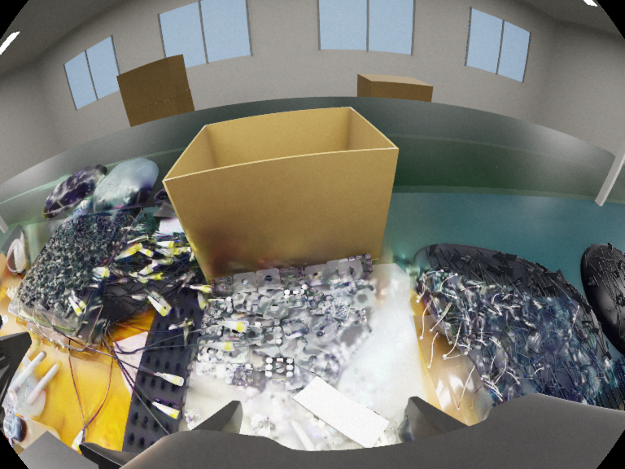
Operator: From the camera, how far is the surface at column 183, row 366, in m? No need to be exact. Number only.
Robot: 0.34
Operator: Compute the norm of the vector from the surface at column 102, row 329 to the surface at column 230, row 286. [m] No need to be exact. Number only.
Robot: 0.31
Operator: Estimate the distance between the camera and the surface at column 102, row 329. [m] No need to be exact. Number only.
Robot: 0.37
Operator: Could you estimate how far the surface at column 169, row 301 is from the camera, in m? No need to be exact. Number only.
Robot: 0.43
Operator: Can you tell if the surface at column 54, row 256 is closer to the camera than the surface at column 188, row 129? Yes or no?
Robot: yes
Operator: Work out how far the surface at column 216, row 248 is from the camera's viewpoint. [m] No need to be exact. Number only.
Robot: 0.42
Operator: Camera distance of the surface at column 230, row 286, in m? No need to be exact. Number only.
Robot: 0.46
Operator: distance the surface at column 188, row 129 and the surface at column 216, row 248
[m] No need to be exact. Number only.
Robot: 1.21
